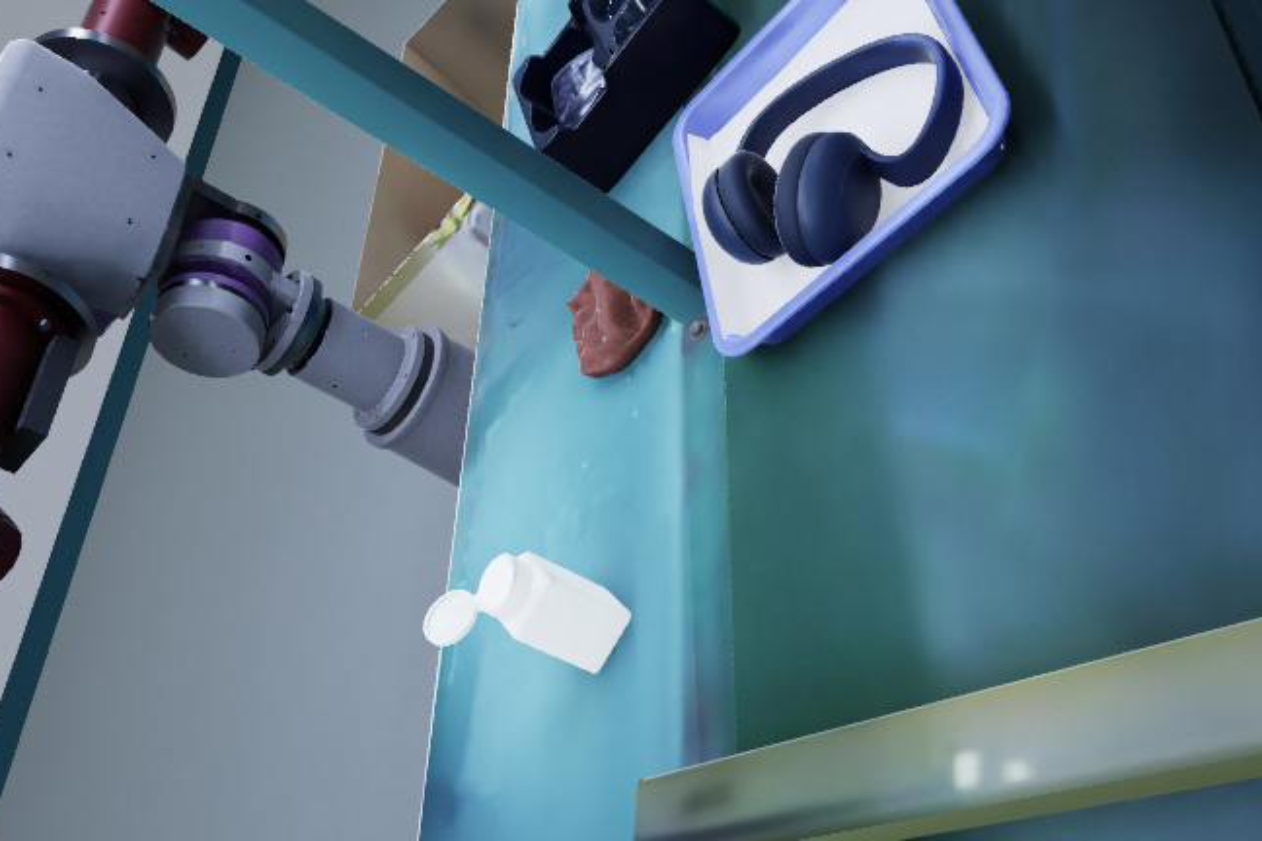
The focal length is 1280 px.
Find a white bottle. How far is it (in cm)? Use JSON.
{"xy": [542, 620], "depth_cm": 90.5}
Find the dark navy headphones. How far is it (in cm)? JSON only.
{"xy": [828, 193], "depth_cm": 85.0}
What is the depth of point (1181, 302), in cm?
66.9
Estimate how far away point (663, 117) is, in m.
1.22
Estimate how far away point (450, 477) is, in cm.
154.5
